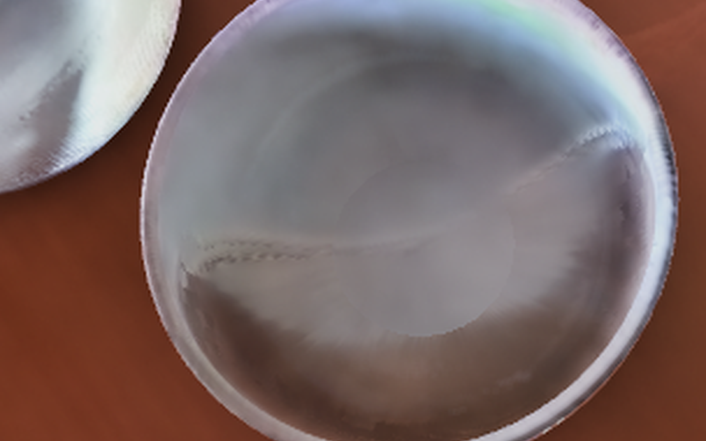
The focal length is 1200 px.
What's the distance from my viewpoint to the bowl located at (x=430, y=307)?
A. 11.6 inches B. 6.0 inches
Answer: A.
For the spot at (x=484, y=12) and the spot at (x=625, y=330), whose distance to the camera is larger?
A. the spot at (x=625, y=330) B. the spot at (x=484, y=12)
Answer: B.
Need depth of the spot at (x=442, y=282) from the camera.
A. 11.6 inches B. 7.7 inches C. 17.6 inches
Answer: A.
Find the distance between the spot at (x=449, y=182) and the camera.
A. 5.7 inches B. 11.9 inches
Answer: B.
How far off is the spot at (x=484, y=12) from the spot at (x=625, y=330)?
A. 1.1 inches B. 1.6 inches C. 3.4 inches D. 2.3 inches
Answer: C.
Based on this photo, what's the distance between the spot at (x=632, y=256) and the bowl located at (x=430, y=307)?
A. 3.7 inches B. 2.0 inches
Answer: B.
